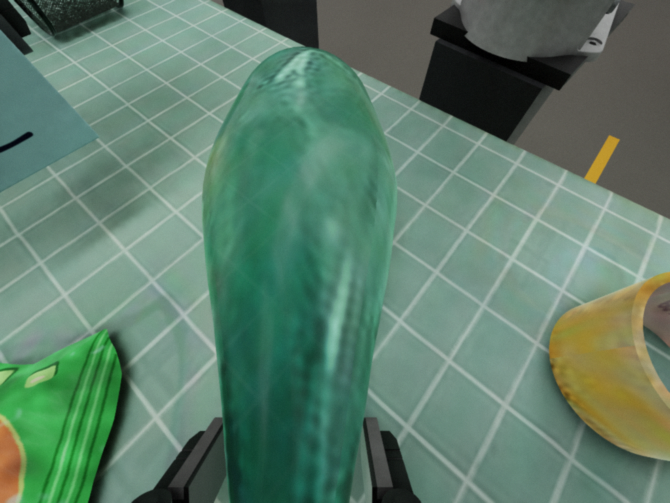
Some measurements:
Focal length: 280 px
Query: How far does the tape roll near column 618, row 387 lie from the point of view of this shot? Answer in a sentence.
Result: The image puts the tape roll near column 618, row 387 at a depth of 13.6 cm.
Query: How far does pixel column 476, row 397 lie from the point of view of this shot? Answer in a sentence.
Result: The image puts pixel column 476, row 397 at a depth of 17.0 cm.
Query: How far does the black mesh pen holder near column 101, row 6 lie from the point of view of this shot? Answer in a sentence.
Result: The image puts the black mesh pen holder near column 101, row 6 at a depth of 35.6 cm.
